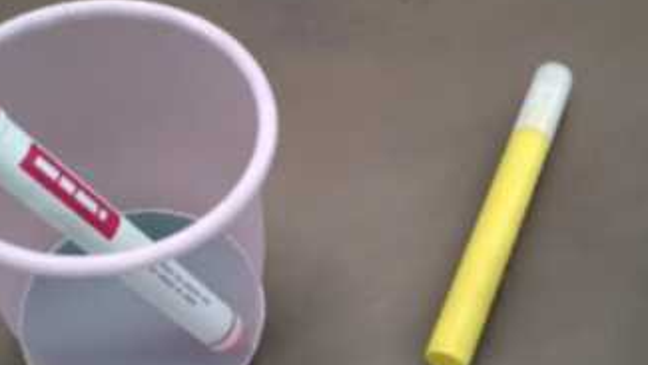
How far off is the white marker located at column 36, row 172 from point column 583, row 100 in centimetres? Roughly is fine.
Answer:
23 centimetres
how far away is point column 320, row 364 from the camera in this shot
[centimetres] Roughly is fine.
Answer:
30 centimetres
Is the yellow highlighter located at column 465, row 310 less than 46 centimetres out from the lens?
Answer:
yes
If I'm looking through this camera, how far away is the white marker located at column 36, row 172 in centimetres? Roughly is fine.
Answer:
23 centimetres
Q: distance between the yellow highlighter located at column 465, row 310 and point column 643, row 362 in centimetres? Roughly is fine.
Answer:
6 centimetres
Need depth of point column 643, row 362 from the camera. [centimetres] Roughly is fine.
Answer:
30 centimetres
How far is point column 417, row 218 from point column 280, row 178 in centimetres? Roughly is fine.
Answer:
5 centimetres
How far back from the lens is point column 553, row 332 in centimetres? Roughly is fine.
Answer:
31 centimetres
